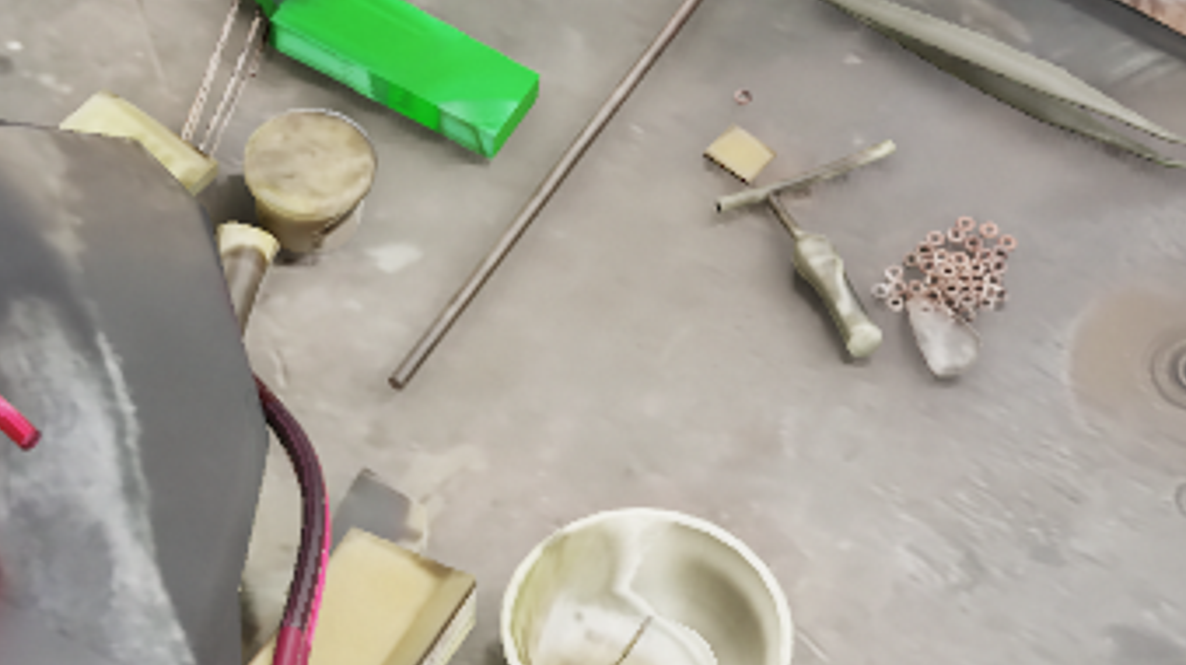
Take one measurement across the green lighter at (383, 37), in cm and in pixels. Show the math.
Real span ≈ 2.7 cm
Endpoints: (355, 90), (405, 0)
Span in the image = √((405 - 355)² + (90 - 0)²) = 103 px
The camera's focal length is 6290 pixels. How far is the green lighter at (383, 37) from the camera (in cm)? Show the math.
Distance = focal length · real span / span in the image = 6290 · 2.7 / 103 = 164.9 cm
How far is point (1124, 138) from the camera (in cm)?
158.9
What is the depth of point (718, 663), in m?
1.486
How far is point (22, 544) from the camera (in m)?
1.443
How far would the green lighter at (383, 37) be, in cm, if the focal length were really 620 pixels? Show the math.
Distance = focal length · real span / span in the image = 620 · 2.7 / 103 = 16.3 cm
